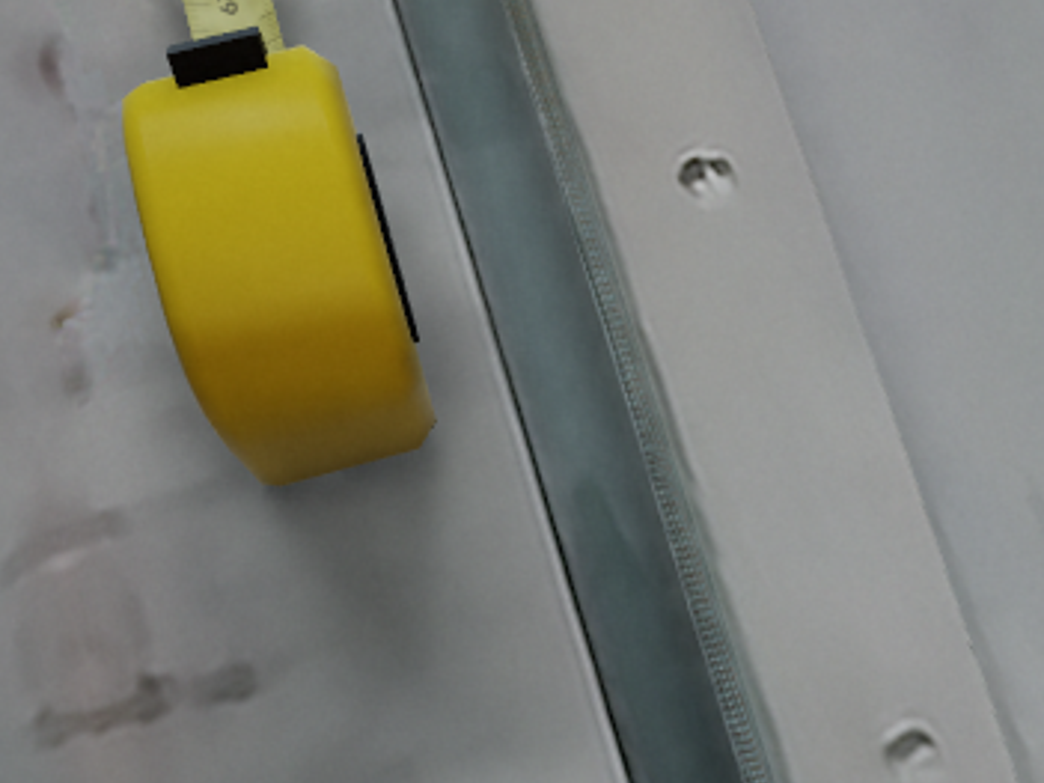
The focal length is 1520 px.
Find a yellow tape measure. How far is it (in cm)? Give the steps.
Location: (295, 275)
Edge pixels: (134, 192), (360, 131)
Size in pixels = √((360 - 134)² + (192 - 131)²) = 234 px
Real size ≈ 3.3 cm
Depth = focal length × real size / size in pixels = 1520 × 3.3 / 234 = 21.4 cm
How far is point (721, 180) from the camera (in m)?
0.26
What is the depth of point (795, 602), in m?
0.24
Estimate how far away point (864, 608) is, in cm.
24.2
